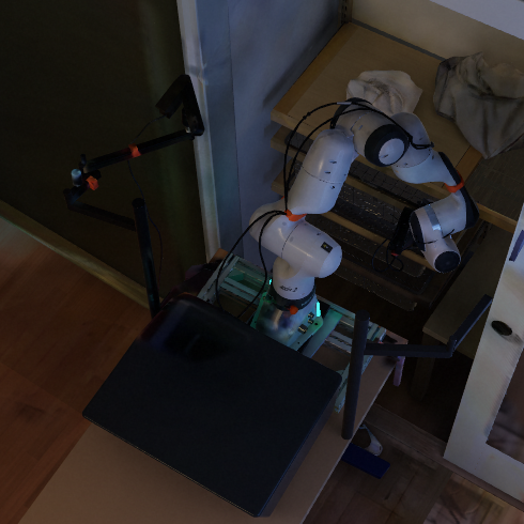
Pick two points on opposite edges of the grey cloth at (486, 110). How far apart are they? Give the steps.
Actual size ≈ 26.2 cm
Edge pixels: (472, 147), (506, 64)
Size in the image = √((506 − 472)² + (147 − 64)²) = 90 px
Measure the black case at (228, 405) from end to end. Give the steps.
Actual size ≈ 53.1 cm
Edge pixels: (129, 347), (308, 452)
Size in the image = √((308 − 129)² + (452 − 347)²) = 208 px
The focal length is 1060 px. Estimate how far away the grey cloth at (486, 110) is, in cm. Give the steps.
Distance = focal length × actual size ÷ size in the image = 1060 × 26.2 ÷ 90 = 308.6 cm
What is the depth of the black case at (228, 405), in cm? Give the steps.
Distance = focal length × actual size ÷ size in the image = 1060 × 53.1 ÷ 208 = 270.6 cm
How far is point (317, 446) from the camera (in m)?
2.767
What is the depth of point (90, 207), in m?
2.581
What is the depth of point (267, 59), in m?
3.060
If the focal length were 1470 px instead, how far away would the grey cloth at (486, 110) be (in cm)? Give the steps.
Distance = focal length × actual size ÷ size in the image = 1470 × 26.2 ÷ 90 = 427.9 cm
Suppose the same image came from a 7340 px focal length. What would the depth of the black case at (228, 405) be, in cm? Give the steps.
Distance = focal length × actual size ÷ size in the image = 7340 × 53.1 ÷ 208 = 1873.8 cm
